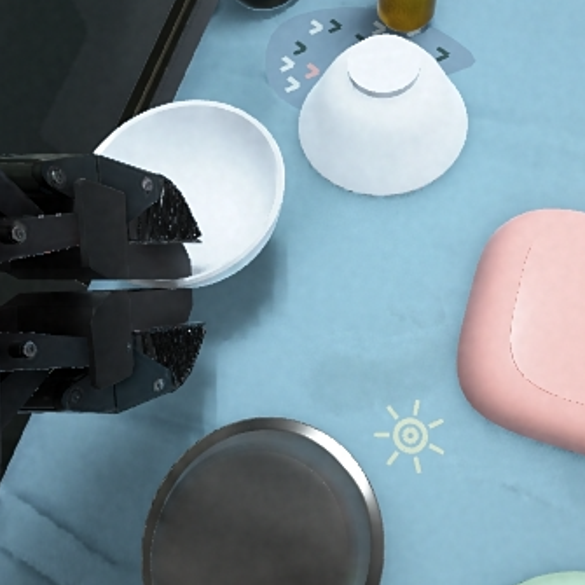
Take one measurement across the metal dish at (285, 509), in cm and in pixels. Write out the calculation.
True span ≈ 12.1 cm
Edge pixels: (141, 553), (383, 553)
Span in the image = 383 − 141 = 242 px
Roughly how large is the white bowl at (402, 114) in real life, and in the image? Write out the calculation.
True span ≈ 9.1 cm
Edge pixels: (328, 68), (438, 178)
Span in the image = √((438 − 328)² + (178 − 68)²) = 156 px
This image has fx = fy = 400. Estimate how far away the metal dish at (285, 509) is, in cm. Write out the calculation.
Distance from the camera = focal length × true span / span in the image = 400 × 12.1 / 242 = 20.0 cm
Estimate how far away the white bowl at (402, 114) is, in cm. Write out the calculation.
Distance from the camera = focal length × true span / span in the image = 400 × 9.1 / 156 = 23.3 cm
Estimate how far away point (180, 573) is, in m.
0.182
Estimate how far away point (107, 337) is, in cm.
11.5
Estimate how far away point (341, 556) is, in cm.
18.0
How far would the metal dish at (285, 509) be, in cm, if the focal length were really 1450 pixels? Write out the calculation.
Distance from the camera = focal length × true span / span in the image = 1450 × 12.1 / 242 = 72.5 cm
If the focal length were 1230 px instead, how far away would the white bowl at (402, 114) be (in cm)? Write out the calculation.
Distance from the camera = focal length × true span / span in the image = 1230 × 9.1 / 156 = 71.8 cm
